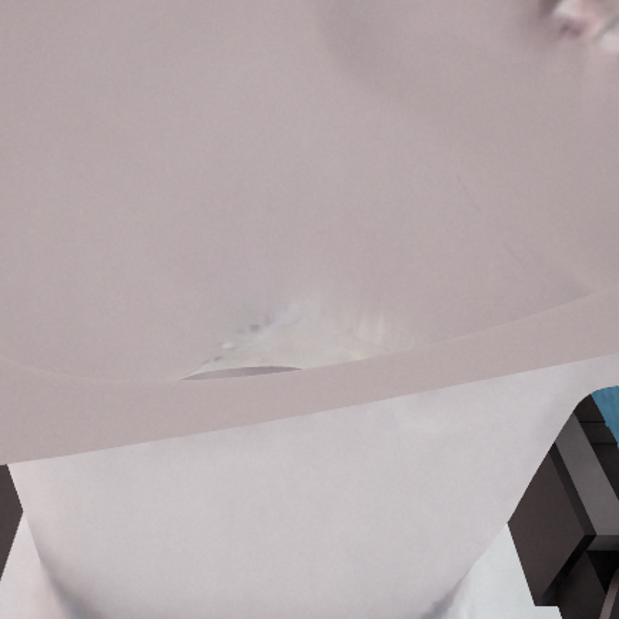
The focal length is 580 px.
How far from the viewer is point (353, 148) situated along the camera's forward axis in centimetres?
11.0

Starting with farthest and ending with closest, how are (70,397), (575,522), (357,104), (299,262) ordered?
1. (299,262)
2. (357,104)
3. (575,522)
4. (70,397)

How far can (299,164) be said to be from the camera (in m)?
0.114

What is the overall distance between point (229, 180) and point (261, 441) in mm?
83

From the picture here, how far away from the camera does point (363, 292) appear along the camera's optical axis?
13.4 cm

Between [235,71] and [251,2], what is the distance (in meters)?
0.012

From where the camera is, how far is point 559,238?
0.339 ft

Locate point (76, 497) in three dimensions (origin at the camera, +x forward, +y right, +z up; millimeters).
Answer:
(55, -22, -18)

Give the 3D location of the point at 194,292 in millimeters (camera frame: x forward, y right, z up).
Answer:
(132, -27, 4)

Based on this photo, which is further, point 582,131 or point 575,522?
point 582,131

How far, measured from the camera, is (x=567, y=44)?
11.9 centimetres

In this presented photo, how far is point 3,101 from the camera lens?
0.074 metres

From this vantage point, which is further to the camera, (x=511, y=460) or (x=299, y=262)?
(x=299, y=262)

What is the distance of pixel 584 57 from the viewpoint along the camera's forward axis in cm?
11.9

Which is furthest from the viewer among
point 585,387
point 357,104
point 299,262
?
point 299,262

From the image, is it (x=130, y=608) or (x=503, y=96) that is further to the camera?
(x=503, y=96)

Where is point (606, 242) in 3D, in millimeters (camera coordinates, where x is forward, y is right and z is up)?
(107, 53, 12)

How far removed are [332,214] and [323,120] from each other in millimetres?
22

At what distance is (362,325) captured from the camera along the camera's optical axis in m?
0.141

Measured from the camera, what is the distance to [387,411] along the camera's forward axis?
40 millimetres

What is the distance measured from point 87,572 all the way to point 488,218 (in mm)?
80

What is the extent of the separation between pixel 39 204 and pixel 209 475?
0.203 feet

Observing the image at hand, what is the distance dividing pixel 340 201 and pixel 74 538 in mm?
81
